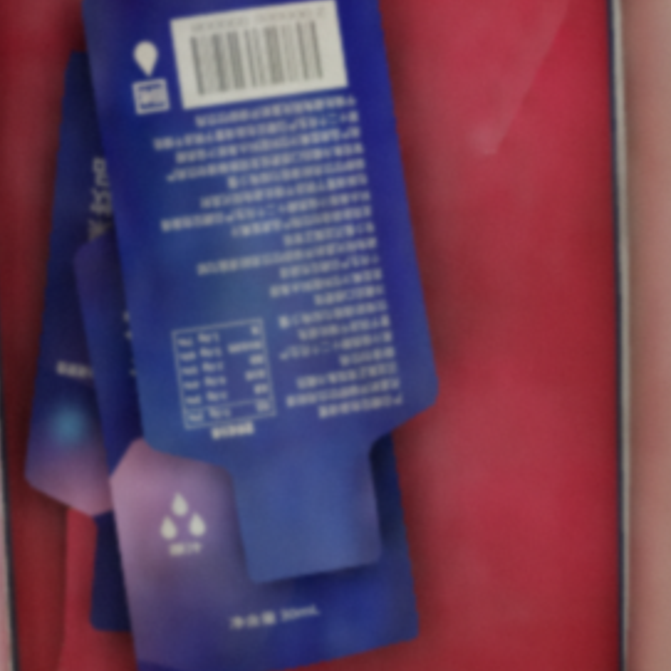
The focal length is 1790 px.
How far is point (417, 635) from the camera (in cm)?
41.7
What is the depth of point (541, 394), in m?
0.44
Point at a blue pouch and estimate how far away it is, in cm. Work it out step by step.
Location: (271, 360)
Edge pixels: (126, 295), (415, 250)
Apparent span = sqrt((415 - 126)^2 + (295 - 250)^2) = 292 px
True span ≈ 6.4 cm
Depth = focal length * true span / apparent span = 1790 * 6.4 / 292 = 39.2 cm
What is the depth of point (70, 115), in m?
0.41
